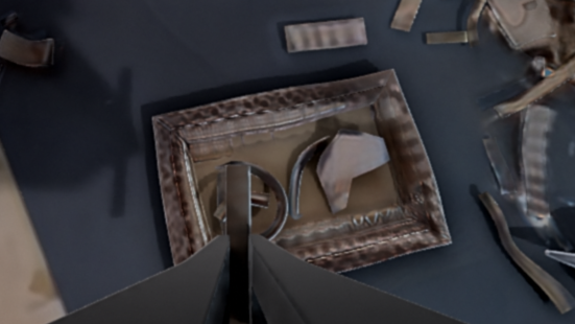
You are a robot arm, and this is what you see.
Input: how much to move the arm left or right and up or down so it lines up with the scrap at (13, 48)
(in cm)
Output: left: 8.9 and up: 4.7
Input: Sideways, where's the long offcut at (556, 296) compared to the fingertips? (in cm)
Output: right: 11.3
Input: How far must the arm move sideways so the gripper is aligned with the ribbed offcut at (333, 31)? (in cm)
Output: right: 4.1
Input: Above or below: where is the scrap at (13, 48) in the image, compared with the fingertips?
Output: above
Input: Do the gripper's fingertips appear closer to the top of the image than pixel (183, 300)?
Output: yes
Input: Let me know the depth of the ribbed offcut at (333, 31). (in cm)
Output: 17.1
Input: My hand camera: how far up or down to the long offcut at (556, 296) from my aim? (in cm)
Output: down: 3.5
